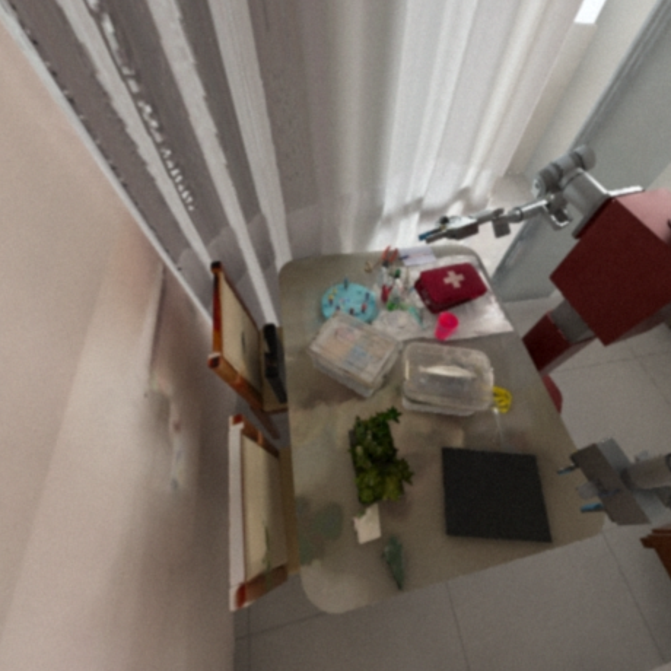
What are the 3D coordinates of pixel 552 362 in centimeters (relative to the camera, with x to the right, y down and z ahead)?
(77.3, 9.5, 102.8)

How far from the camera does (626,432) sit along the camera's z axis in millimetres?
1579

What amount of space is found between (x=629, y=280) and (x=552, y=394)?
0.874m

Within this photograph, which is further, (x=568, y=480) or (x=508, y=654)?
(x=508, y=654)

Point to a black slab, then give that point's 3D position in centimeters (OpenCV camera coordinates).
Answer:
[487, 505], at (39.9, 43.6, 77.6)

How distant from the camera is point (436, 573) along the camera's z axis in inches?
28.75

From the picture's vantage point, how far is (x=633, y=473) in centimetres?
49.9

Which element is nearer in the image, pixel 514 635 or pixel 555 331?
pixel 555 331

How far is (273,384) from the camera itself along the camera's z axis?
1.073 m

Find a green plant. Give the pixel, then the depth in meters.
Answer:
(375, 432), 0.826 meters

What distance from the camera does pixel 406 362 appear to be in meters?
0.868

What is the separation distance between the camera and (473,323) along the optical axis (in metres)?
1.078

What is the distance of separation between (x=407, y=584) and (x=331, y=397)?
486mm

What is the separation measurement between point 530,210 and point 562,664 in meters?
1.767

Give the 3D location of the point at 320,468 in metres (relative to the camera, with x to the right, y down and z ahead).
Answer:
(-0.028, 0.353, 0.861)

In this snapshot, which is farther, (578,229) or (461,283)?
(461,283)

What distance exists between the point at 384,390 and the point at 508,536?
48.2 cm

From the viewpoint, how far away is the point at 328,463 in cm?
86.8

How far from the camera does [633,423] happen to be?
160.1 centimetres
